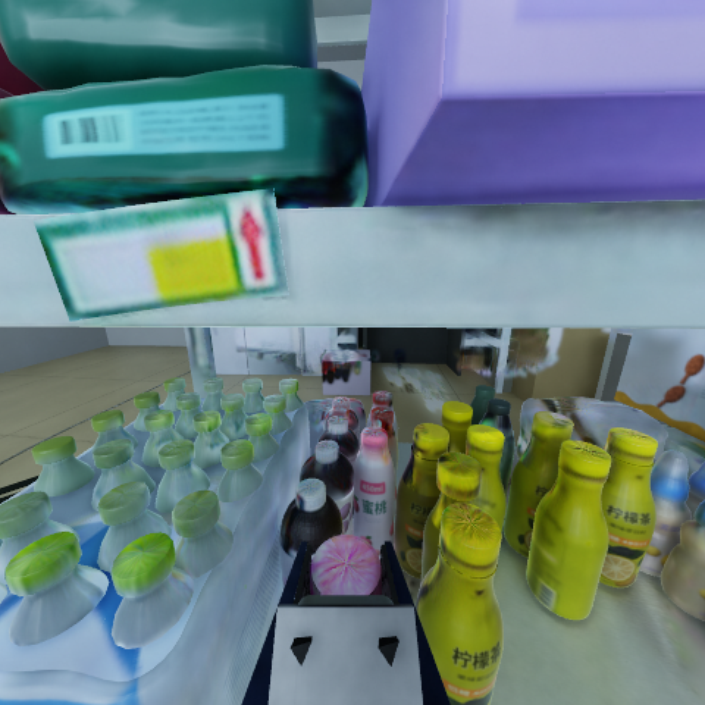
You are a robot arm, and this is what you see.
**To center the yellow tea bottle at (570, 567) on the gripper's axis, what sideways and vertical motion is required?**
Right 0.251 m and down 0.106 m.

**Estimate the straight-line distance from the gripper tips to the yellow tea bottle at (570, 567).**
Approximately 0.323 m.

